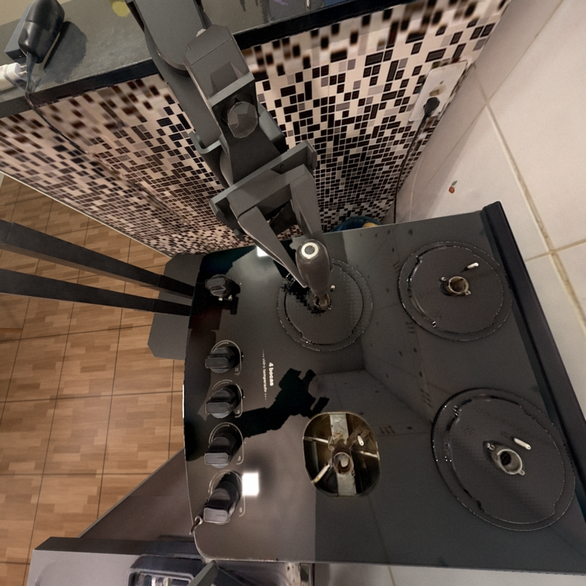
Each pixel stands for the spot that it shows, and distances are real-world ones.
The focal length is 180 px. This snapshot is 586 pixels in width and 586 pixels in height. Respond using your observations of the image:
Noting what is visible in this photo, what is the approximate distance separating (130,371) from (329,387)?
5.175 feet

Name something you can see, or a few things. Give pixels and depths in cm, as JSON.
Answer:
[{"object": "black stove knob", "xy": [225, 499], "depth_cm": 26.7}]

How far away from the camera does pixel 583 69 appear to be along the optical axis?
253mm

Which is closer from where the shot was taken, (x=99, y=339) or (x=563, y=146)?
(x=563, y=146)

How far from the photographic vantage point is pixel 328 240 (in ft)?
1.146

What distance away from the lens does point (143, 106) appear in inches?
16.63

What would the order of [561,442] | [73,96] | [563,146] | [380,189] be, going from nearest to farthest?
1. [561,442]
2. [563,146]
3. [73,96]
4. [380,189]

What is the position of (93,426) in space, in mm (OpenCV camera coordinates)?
(-1328, 889, 1222)

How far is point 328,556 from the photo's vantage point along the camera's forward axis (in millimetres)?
254

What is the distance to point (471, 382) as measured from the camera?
0.895ft

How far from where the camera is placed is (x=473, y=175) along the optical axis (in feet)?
1.420

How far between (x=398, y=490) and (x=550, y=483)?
0.184 metres

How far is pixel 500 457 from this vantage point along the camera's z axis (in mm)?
254

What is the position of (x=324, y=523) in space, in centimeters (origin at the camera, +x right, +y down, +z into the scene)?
(4.5, 32.9, 26.2)

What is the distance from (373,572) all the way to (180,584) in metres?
0.328

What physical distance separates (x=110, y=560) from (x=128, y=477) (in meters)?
1.237

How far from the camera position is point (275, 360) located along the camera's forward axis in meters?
0.318

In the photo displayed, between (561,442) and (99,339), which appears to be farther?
(99,339)
